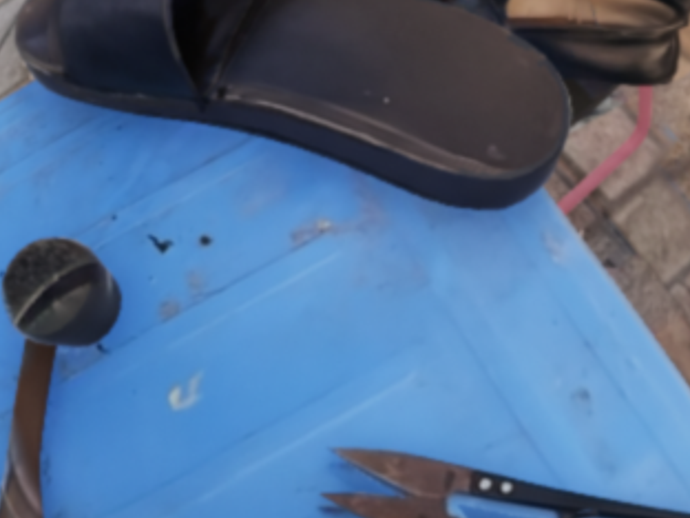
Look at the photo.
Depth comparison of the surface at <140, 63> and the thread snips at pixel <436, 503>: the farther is the surface at <140, 63>.
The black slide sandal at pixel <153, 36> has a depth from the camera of 9.1 in.
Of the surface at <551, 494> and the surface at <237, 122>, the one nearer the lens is the surface at <551, 494>.
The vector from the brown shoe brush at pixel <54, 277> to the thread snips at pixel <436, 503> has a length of 6.2 in.
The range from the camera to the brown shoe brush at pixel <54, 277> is 8.6 in.
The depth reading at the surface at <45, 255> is 8.8 in.
